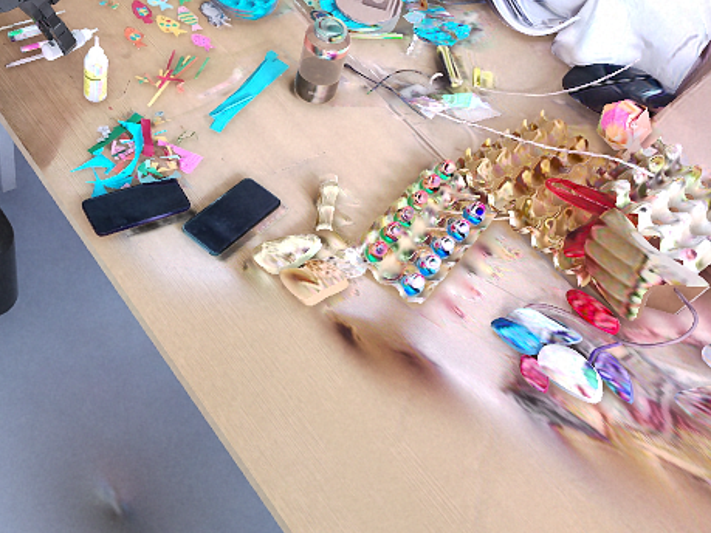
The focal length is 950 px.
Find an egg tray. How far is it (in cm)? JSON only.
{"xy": [440, 240], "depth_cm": 152.9}
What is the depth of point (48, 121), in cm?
162.0
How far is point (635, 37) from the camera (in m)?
1.825
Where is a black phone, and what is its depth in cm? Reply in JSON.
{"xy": [247, 209], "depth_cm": 154.6}
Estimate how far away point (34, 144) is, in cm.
158.2
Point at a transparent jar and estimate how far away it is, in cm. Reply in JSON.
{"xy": [330, 62], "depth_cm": 166.9}
